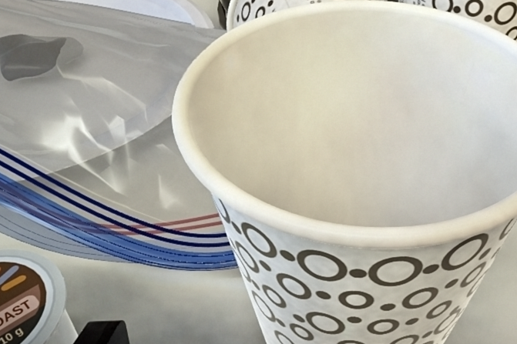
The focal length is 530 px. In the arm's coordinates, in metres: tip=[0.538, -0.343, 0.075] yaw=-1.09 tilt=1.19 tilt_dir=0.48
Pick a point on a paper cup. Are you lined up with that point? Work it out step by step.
Paper cup: at (427, 164)
Spot straight below the gripper: (324, 336)
Offset right in the picture ≈ 0.034 m
Offset up in the picture ≈ 0.062 m
Picture right, in the arm's axes = (cos(yaw), sin(yaw)) = (cos(-1.09), sin(-1.09)) = (0.462, -0.887)
Picture up, in the arm's axes = (-sin(yaw), cos(yaw)) = (0.887, 0.462)
Move = offset right · picture right + offset up · picture up = 0.034 · (0.462, -0.887) + 0.062 · (0.887, 0.462) = (0.071, -0.002) m
Goal = tip + move = (0.538, -0.343) + (0.071, -0.002) = (0.609, -0.345) m
Length of the move = √(0.071² + (-0.002)²) = 0.071 m
Lined up (within 0.02 m)? 0.071 ≥ 0.02, so no
